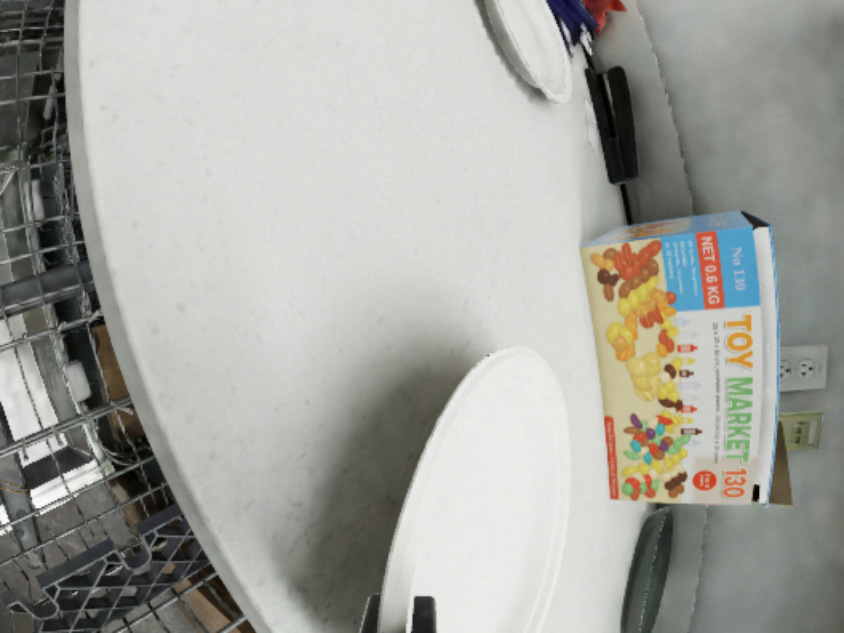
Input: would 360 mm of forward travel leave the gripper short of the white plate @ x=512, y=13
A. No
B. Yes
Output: A
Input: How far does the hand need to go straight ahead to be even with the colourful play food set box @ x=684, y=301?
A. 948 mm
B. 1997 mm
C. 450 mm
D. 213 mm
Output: D
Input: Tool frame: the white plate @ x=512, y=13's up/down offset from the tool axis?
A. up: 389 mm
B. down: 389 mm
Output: A
